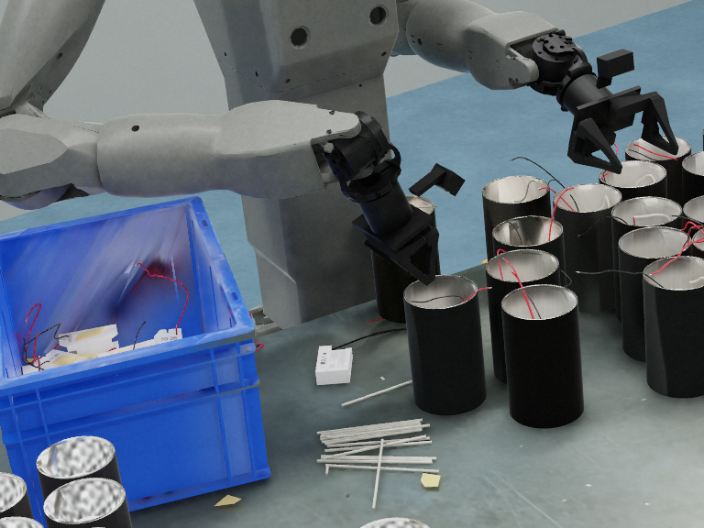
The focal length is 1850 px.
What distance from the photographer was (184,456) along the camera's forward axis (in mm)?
2251

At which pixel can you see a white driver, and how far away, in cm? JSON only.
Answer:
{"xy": [90, 339], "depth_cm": 251.8}

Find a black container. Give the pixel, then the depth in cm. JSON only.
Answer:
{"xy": [447, 350], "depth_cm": 233.6}

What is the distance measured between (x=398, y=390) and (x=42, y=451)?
0.50 meters

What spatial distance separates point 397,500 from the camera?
2219 millimetres

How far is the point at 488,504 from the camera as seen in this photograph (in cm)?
219.0

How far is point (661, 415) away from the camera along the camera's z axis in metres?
2.33

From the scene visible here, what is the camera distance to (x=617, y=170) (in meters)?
2.38

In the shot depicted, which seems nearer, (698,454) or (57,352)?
(698,454)

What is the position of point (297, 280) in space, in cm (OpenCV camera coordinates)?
(-7.9, 2.3, 266.9)

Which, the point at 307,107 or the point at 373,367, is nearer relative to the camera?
the point at 307,107

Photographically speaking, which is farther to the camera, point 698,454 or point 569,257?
point 569,257

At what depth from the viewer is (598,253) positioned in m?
2.54

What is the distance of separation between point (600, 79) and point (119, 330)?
0.74 m

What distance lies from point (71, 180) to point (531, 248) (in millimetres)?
609

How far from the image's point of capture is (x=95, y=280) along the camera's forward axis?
8.275 feet

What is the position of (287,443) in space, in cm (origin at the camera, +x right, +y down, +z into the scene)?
(-8.2, 22.9, 236.1)

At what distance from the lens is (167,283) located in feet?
8.35

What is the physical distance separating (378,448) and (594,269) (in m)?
0.44
